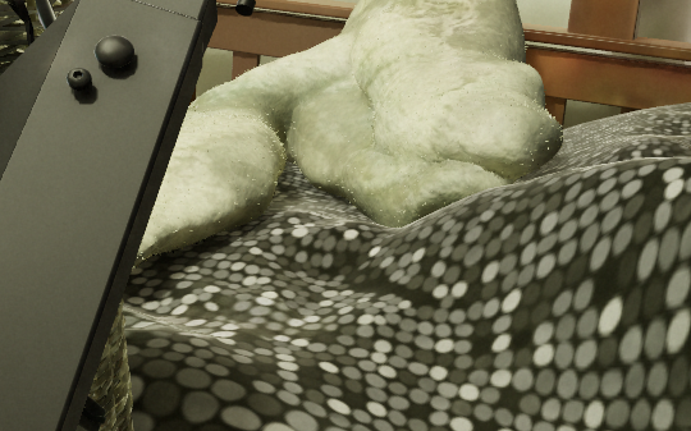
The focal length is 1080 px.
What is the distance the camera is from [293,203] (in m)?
0.976

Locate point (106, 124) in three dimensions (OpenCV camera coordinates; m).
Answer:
(-0.060, -0.023, 0.273)

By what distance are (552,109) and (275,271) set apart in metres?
0.563

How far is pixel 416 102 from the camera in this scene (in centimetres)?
92.0

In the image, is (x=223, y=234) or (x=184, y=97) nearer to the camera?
(x=184, y=97)

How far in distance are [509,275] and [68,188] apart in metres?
0.520

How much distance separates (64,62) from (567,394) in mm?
482

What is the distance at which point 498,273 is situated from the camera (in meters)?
0.756

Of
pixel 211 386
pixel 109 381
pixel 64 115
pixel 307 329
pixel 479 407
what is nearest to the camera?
pixel 64 115

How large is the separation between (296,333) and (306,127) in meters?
0.378

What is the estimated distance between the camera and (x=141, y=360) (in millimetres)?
640

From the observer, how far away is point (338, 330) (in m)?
0.738

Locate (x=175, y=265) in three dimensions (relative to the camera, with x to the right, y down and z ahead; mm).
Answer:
(-130, 38, 826)

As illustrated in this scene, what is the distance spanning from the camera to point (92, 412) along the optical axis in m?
0.426

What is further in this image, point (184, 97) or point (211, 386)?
point (211, 386)

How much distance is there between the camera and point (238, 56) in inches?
54.98

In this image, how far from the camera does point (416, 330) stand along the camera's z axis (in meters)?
0.741
